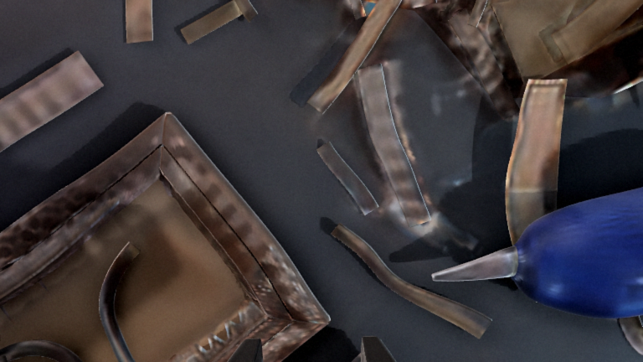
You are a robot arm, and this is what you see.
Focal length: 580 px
jaw tips to the blue hot glue gun forward along the approach axis = 2.9 centimetres
jaw tips to the curved scrap seen at 15,350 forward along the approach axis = 3.0 centimetres
jaw tips to the long offcut seen at 472,321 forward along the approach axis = 3.5 centimetres
jaw tips to the ribbed offcut seen at 22,118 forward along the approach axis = 6.3 centimetres
